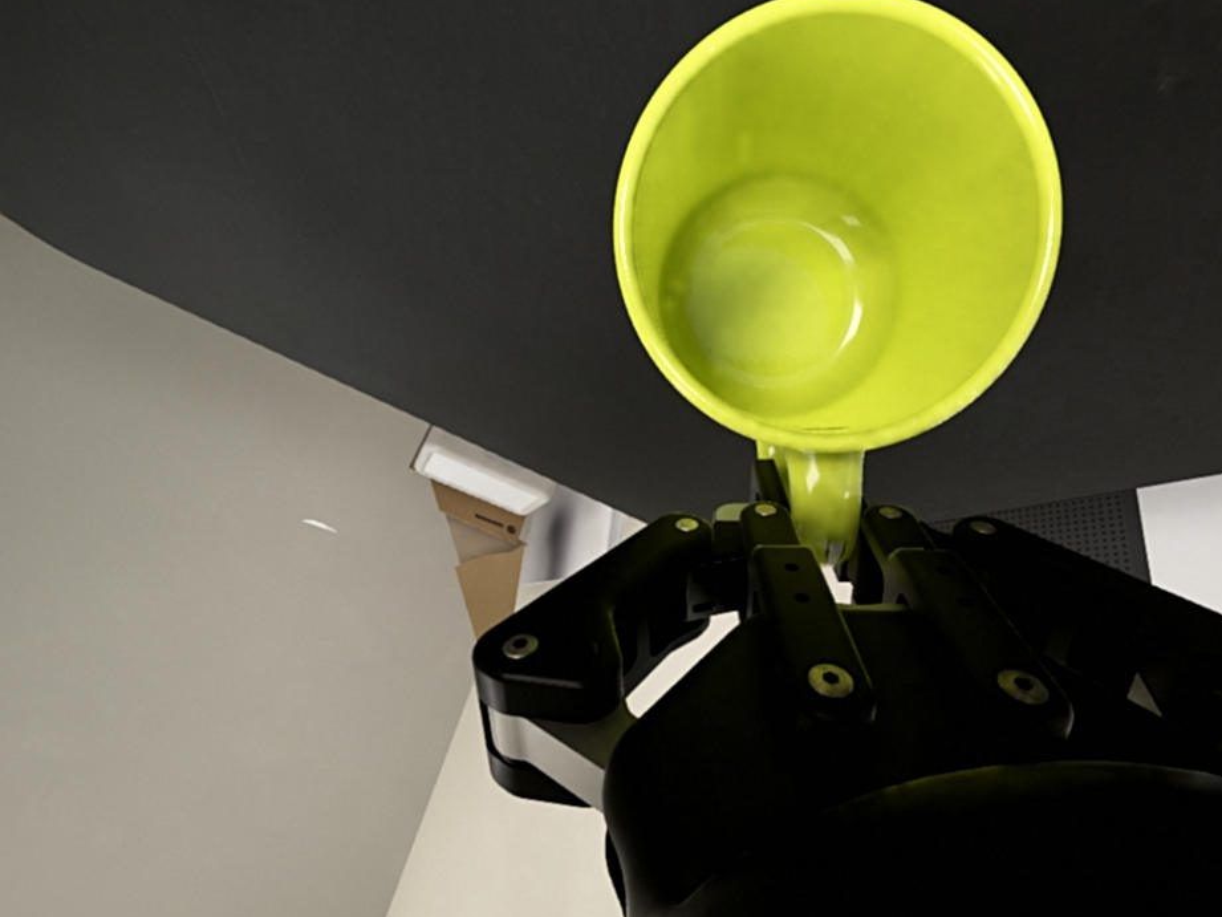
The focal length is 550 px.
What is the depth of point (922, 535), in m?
0.117
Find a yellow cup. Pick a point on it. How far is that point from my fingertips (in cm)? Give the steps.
Where the fingertips would meet: at (793, 486), depth ≈ 17.3 cm
Yellow cup: at (890, 289), depth ≈ 18.2 cm
Forward = object depth - fingertip depth = 18.2 - 17.3 = 0.9 cm
Right of the fingertips ≈ 3.4 cm
Down from the fingertips ≈ -6.4 cm
Straight-line distance = √(forward² + right² + down²) = √(0.9² + 3.4² + (-6.4)²) = 7.3 cm
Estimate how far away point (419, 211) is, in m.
0.290
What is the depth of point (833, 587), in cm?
101.3
